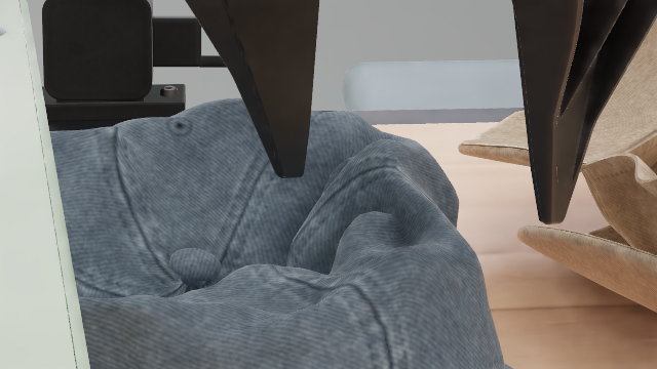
What's the distance to the tan cap seen at (612, 255) from the camera position in cm? 55
Compute the depth of the spot at pixel (384, 67) in camera coordinates. (in cm) 222
Not the pixel distance, the real one: how far is the tan cap seen at (612, 255) from the spot at pixel (541, 125) in cm? 11
The spot at pixel (132, 301) — depth in cm? 44
